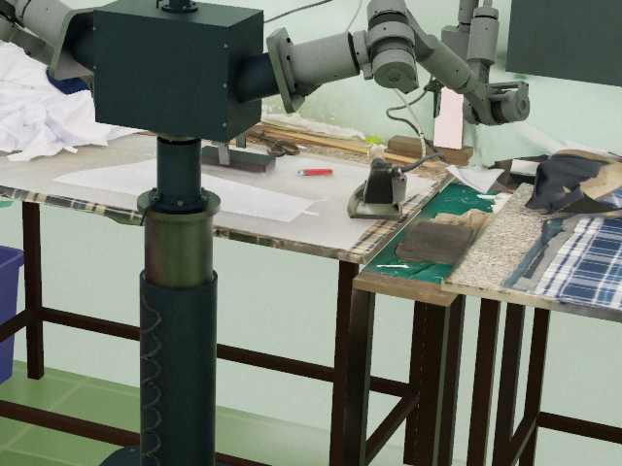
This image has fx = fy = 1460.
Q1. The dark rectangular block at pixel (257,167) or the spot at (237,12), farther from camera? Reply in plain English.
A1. The dark rectangular block at pixel (257,167).

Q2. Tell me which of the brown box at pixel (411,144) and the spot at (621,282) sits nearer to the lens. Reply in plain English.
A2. The spot at (621,282), it seems.

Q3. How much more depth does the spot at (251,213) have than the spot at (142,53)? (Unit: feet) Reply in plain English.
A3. Looks like 1.6 feet.

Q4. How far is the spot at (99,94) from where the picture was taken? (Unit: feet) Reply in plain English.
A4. That's 8.9 feet.

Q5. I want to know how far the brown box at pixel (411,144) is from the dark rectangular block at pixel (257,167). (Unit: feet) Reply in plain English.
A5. They're about 1.4 feet apart.

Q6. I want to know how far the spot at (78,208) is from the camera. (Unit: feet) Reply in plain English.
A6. Looks like 10.4 feet.

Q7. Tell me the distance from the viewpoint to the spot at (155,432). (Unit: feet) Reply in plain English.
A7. That's 9.6 feet.

